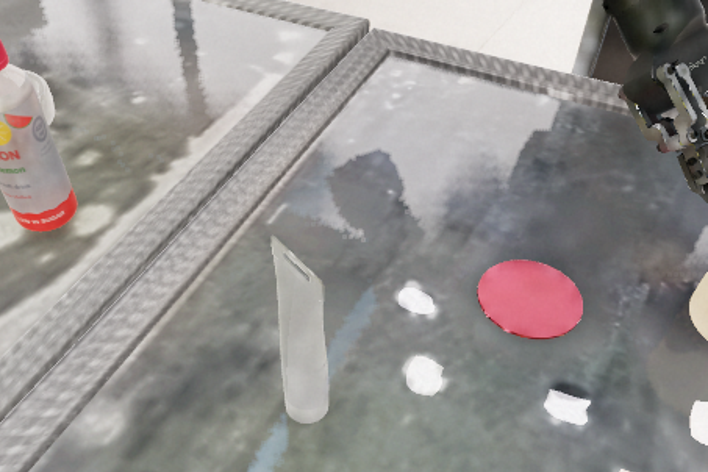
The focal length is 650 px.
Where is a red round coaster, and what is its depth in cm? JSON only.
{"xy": [522, 291], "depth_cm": 57.8}
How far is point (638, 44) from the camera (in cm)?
44.1
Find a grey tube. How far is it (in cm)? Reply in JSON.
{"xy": [307, 380], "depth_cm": 45.3}
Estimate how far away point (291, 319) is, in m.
0.42
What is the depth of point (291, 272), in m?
0.40
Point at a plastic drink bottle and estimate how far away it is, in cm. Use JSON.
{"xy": [7, 122], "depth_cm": 53.5}
